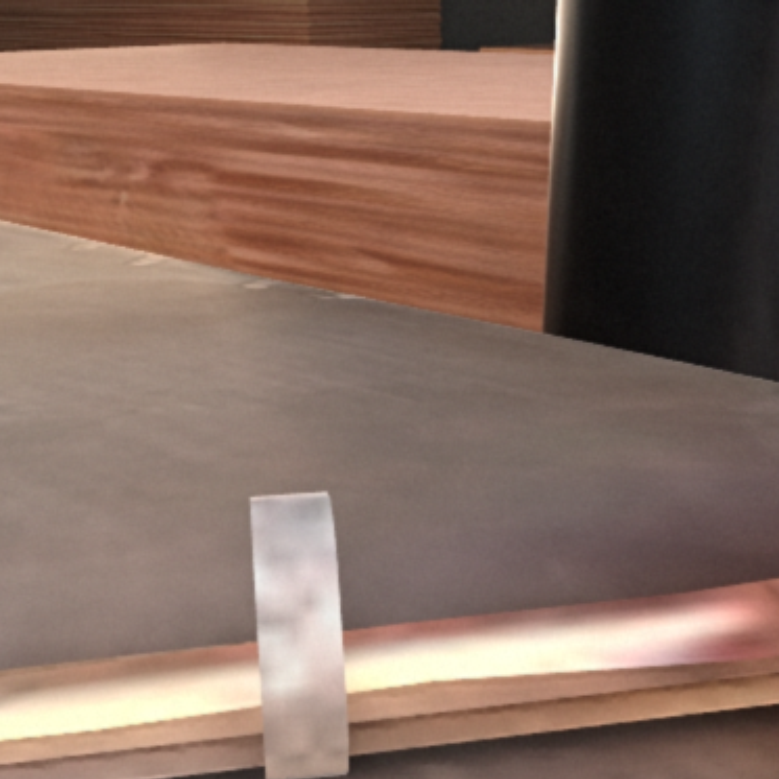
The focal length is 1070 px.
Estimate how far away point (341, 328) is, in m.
0.408
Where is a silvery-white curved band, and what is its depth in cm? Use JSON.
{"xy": [316, 723], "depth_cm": 15.9}
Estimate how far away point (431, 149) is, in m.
1.104
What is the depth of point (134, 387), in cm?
34.3
